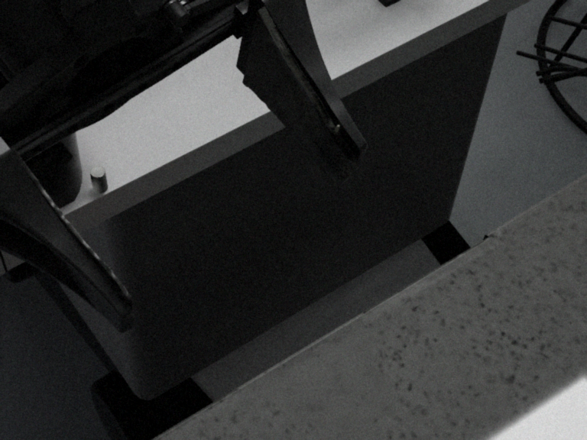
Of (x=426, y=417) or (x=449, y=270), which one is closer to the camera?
(x=426, y=417)

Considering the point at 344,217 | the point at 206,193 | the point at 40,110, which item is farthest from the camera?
the point at 344,217

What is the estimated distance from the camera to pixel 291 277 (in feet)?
3.338

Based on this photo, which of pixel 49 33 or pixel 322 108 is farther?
pixel 322 108

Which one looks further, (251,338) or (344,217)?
(251,338)

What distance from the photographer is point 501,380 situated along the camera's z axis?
383mm

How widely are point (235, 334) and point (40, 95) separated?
692mm

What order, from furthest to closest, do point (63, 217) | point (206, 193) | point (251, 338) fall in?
point (251, 338)
point (206, 193)
point (63, 217)

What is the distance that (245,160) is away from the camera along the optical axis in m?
0.818

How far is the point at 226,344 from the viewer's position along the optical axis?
1035 mm

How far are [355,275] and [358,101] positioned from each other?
29.6cm

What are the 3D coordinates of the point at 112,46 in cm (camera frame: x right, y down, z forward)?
(-6.4, -6.2, 36.5)

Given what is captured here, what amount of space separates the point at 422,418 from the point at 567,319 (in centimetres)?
7.4

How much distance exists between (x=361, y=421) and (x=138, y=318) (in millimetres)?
545

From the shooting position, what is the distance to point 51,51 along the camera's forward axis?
353 mm

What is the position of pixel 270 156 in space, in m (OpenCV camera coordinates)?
(-0.018, -0.052, 0.836)

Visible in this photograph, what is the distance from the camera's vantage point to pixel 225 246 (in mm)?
894

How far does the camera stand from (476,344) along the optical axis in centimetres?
39.1

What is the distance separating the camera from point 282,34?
38.1 centimetres

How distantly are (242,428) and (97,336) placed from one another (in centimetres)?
70.4

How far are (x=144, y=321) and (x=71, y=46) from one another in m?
0.569

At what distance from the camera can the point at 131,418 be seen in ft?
3.567

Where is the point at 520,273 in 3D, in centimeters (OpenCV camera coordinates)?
(9.1, 2.1, 41.1)
